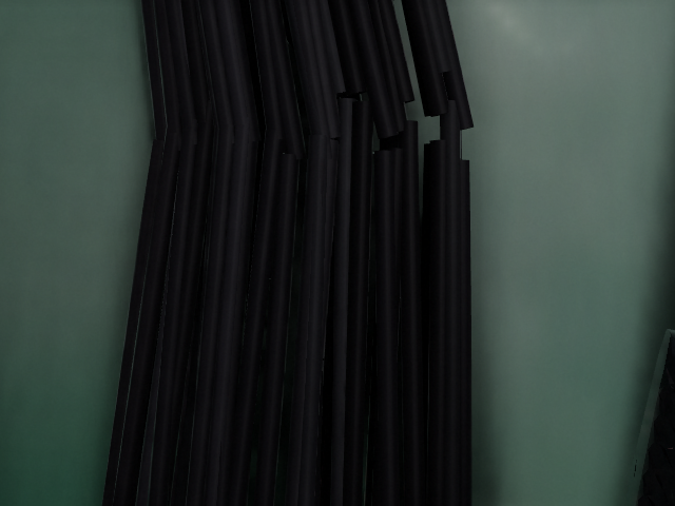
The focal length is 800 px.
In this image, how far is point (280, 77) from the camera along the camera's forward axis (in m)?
0.11

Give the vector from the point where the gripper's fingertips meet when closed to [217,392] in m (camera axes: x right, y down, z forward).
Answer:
(-0.012, -0.002, 0.020)

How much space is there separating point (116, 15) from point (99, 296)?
49 millimetres

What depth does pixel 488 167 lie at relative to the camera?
0.14 m

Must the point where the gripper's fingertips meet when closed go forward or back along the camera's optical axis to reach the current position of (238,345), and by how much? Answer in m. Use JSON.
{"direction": "forward", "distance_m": 0.020}

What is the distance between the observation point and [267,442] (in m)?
0.12

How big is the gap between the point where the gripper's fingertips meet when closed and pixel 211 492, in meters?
0.03

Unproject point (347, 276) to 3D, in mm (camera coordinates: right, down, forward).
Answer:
(1, 3, 114)

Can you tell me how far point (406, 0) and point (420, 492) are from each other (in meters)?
0.07

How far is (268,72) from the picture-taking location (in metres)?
0.11

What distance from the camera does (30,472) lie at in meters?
0.14

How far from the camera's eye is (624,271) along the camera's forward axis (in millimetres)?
139

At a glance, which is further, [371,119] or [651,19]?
[651,19]

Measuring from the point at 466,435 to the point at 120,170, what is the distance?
7.4 centimetres

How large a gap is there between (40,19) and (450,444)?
0.10 meters

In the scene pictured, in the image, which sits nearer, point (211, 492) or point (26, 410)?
point (211, 492)

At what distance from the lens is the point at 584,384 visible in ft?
0.46

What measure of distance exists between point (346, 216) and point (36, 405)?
6.8 cm

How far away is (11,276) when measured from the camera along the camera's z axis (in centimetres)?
14.0

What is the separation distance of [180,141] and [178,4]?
0.02m

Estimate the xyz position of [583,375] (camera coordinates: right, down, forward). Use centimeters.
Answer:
(4.3, 2.1, 13.9)

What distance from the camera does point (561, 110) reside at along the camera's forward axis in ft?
0.45

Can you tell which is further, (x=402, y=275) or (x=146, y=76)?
(x=146, y=76)

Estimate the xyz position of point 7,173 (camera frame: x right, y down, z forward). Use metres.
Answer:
(-0.057, -0.014, 0.140)

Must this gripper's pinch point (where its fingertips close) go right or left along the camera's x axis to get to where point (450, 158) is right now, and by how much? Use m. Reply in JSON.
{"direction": "right", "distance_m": 0.021}
